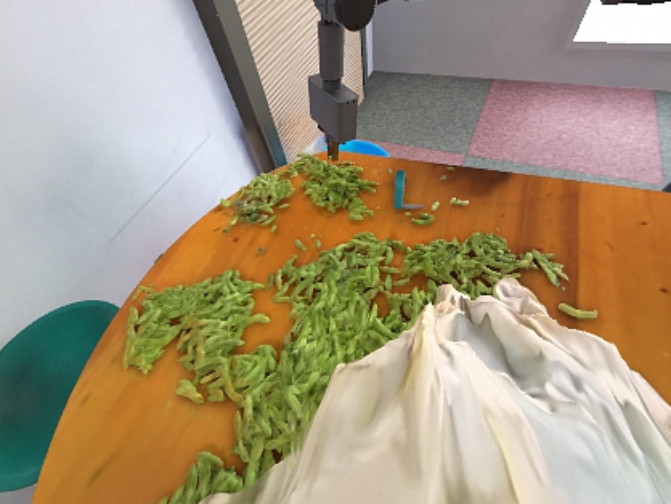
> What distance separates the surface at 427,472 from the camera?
0.289 m
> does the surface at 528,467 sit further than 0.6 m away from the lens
No
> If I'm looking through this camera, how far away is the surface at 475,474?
0.291 m
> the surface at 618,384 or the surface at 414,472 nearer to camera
The surface at 414,472
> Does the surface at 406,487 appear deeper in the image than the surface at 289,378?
No
